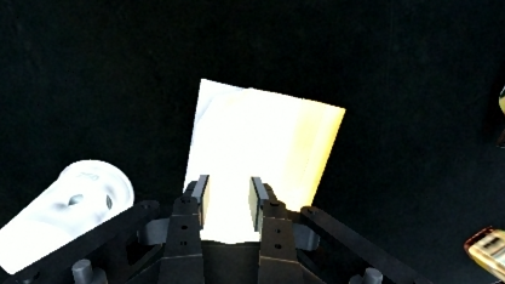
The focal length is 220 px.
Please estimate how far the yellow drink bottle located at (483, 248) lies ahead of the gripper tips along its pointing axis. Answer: 4.5 in
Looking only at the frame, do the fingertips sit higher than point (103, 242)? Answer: yes
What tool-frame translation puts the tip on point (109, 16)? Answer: 3.9 in to the left, then 4.9 in up, then 2.9 in forward
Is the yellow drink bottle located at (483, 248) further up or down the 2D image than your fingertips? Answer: down
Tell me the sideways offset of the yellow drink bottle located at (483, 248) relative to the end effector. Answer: 14.4 in to the right
